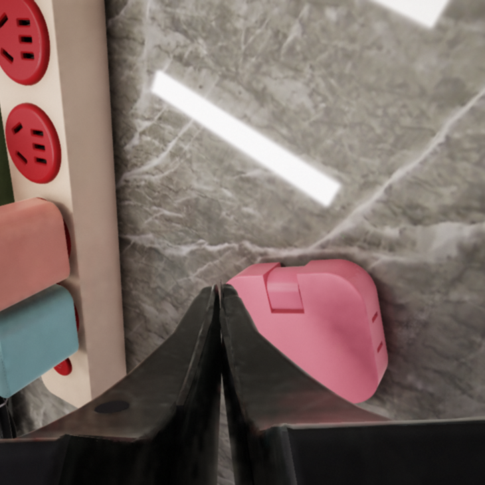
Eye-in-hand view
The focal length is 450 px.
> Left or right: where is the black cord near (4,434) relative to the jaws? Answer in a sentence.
In the photo, the black cord near (4,434) is found to the left of the gripper.
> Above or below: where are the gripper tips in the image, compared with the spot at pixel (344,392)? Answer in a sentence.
The gripper tips appear above the spot at pixel (344,392) in the image.
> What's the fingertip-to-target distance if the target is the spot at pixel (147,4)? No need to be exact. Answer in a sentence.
The straight-line distance between the gripper tips and the spot at pixel (147,4) is 13 cm.
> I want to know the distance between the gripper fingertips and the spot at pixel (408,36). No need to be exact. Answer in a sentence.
The spot at pixel (408,36) sits 10 cm from the gripper's fingertips.
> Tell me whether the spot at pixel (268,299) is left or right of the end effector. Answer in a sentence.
Horizontally, the spot at pixel (268,299) is offset from the gripper to the right.
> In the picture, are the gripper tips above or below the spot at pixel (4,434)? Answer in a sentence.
In the picture, the gripper tips are above the spot at pixel (4,434).
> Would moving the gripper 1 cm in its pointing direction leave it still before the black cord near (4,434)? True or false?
True
